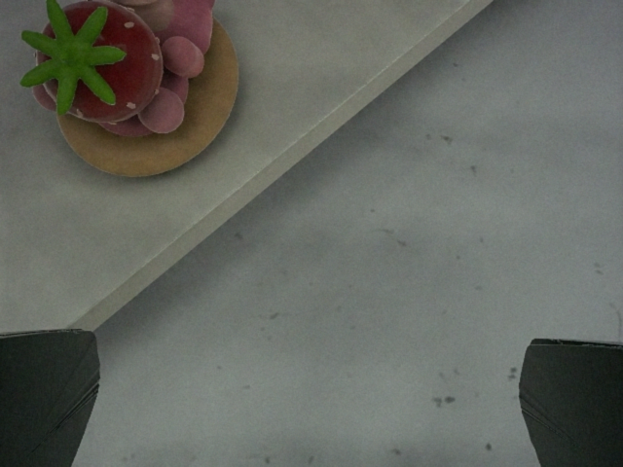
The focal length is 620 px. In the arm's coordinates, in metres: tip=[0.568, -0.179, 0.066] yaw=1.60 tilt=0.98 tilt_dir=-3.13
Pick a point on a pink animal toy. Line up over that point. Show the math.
Pink animal toy: pixel (148, 119)
Spot straight below the gripper: (300, 401)
Error right in the image ≈ -0.040 m
Error up in the image ≈ 0.063 m
Image right, in the arm's axes = (cos(yaw), sin(yaw)) = (cos(1.60), sin(1.60)) = (-0.029, 1.000)
Image up, in the arm's axes = (-sin(yaw), cos(yaw)) = (-1.000, -0.029)
Move = error right × image right + error up × image up = -0.040 × (-0.029, 1.000) + 0.063 × (-1.000, -0.029) = (-0.062, -0.042) m
Target = tip + move = (0.568, -0.179) + (-0.062, -0.042) = (0.506, -0.221) m
Length of the move = √((-0.062)² + (-0.042)²) = 0.075 m
Lined up before moving (within 0.02 m)? 0.075 ≥ 0.02, so no
